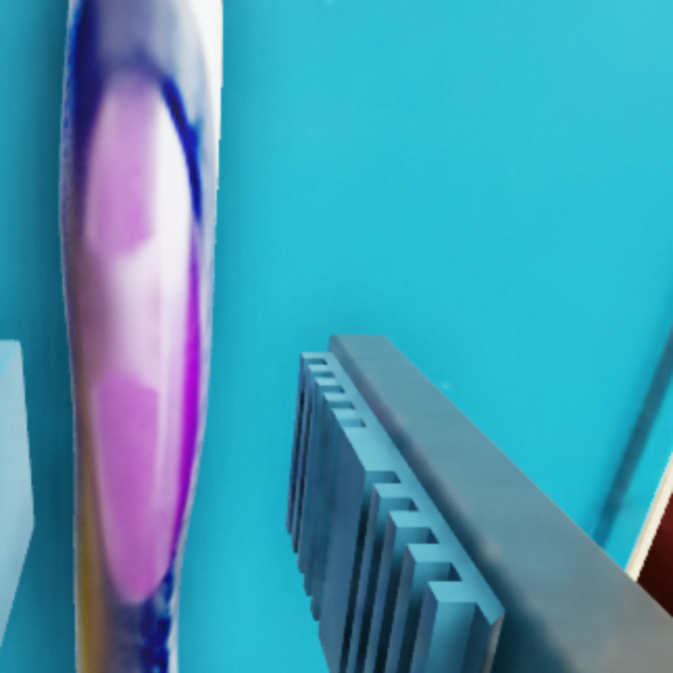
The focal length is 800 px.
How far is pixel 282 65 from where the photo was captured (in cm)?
9.9

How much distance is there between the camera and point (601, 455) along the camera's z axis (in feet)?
0.402

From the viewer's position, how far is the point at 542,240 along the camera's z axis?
11.1cm

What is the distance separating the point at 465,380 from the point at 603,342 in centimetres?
1.9

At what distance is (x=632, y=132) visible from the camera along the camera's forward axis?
110mm

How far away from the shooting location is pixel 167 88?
0.084 metres

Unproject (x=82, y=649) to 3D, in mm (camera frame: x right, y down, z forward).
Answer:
(-36, 44, 102)

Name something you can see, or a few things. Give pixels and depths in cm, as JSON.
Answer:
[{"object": "purple toothbrush", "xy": [136, 278], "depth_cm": 8.8}]

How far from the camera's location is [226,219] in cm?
10.2

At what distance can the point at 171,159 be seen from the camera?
0.086 m

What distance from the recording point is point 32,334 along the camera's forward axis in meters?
0.100

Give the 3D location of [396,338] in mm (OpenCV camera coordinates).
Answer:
(7, 1, 111)

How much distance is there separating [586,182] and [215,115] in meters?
0.048

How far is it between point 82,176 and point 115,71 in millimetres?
10

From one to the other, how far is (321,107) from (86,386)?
1.67 inches
